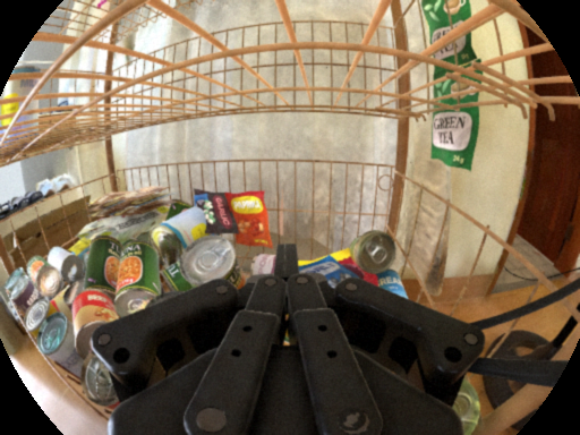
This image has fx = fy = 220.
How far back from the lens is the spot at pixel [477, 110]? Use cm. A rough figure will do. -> 12 cm
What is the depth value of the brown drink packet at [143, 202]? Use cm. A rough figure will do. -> 30 cm
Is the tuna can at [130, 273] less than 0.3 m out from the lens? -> yes
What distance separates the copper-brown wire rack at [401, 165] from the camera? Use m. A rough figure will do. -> 0.31 m
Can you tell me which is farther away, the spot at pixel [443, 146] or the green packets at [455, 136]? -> the spot at pixel [443, 146]
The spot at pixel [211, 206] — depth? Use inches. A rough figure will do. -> 13 in
